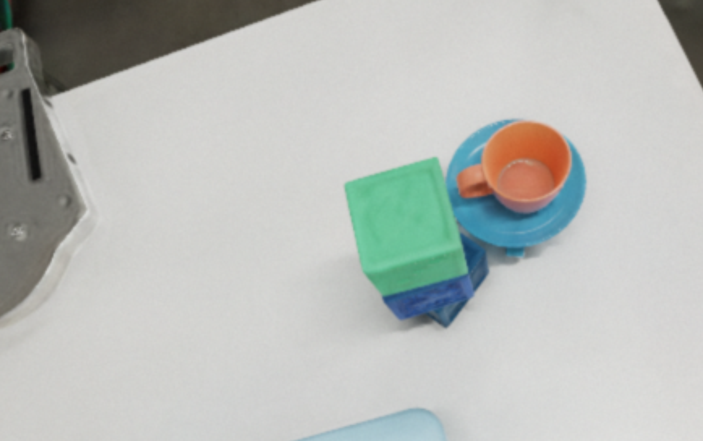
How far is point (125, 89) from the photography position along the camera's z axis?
0.633 meters

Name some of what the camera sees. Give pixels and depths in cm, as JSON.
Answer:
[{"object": "orange cup", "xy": [530, 164], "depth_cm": 45.9}]

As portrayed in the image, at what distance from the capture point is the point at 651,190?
476 mm

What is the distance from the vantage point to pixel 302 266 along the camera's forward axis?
0.526m

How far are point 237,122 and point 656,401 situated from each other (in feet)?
1.339

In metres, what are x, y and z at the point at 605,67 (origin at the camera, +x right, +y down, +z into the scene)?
(0.208, -0.123, 0.522)

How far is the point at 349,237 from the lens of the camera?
1.721ft

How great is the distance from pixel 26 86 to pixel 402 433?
479 mm

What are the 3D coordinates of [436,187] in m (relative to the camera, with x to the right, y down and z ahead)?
(0.047, -0.017, 0.346)

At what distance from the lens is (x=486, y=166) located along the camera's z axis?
0.438 metres

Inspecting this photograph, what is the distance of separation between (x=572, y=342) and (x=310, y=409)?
200 millimetres

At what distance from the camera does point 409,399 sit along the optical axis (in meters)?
0.466

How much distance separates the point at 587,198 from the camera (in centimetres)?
48.6

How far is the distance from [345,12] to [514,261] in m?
0.278

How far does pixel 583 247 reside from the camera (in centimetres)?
47.3
